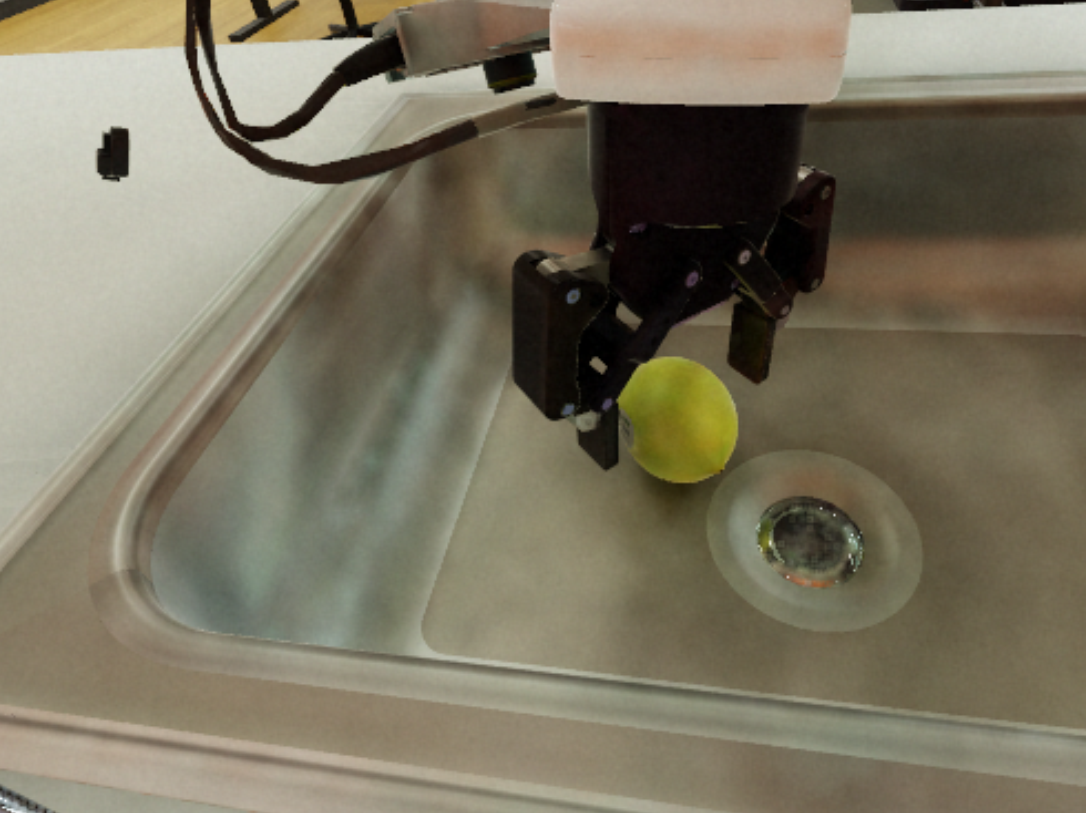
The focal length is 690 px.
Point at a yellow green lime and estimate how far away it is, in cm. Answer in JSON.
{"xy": [685, 419], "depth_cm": 29.1}
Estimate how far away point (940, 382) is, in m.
0.355
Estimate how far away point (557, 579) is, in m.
0.291
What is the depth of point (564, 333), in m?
0.231
